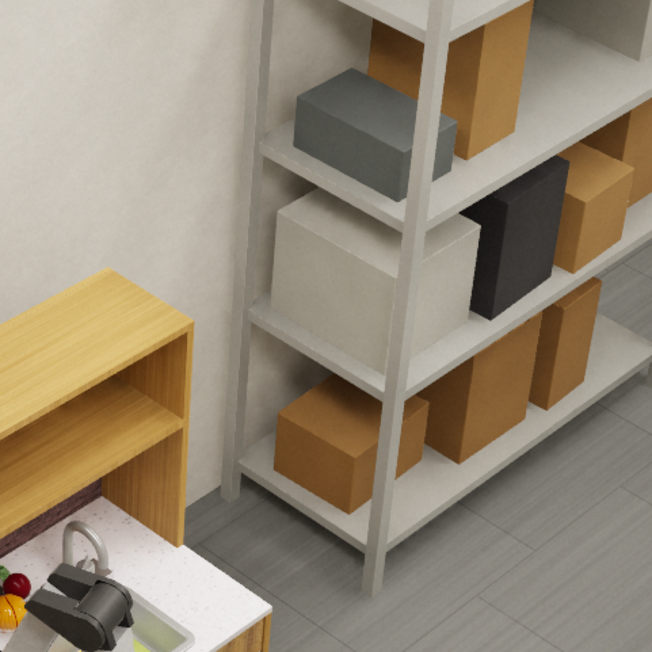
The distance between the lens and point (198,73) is 13.7 feet.
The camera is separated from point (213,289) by 14.9 feet.
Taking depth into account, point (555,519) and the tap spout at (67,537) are 4.9 feet apart.
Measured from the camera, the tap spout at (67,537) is 12.2 feet away.
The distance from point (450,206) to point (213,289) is 1.9 feet.
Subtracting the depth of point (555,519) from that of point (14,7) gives -3.8 feet.
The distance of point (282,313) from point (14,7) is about 3.5 feet.
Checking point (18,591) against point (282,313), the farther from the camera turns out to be point (282,313).
